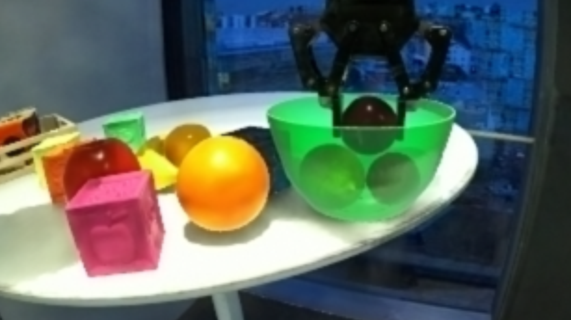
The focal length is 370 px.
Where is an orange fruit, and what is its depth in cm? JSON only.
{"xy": [211, 185], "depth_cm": 23.1}
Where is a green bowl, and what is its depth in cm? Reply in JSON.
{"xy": [382, 160], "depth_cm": 23.0}
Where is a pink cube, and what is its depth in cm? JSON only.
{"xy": [121, 235], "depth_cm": 20.7}
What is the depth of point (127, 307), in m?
1.320
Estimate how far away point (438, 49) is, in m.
0.277
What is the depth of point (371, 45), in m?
0.288
